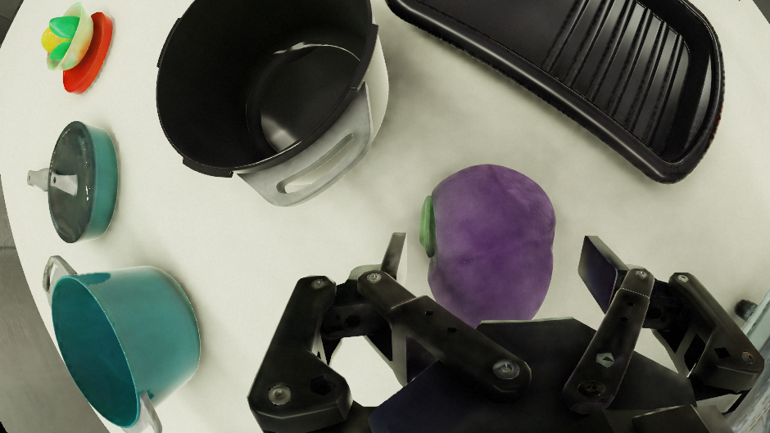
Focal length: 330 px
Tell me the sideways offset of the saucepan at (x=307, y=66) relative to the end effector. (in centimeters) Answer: 11.6 centimetres to the left
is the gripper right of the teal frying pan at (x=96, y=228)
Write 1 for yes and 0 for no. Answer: 1
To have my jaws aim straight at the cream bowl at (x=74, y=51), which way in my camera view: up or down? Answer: Up
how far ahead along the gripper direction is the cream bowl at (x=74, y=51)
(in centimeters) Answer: ~5.0 centimetres
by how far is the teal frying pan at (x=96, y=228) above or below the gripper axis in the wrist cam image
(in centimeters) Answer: 2.0 centimetres down
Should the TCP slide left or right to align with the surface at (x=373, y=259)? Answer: Left
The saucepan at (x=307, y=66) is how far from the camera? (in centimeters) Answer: ~20.7 centimetres
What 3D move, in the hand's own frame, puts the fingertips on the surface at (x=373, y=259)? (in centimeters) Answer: 6.7 centimetres to the left, 2.7 centimetres down, 2.4 centimetres forward
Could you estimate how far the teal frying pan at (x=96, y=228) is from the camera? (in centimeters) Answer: ~19.3 centimetres
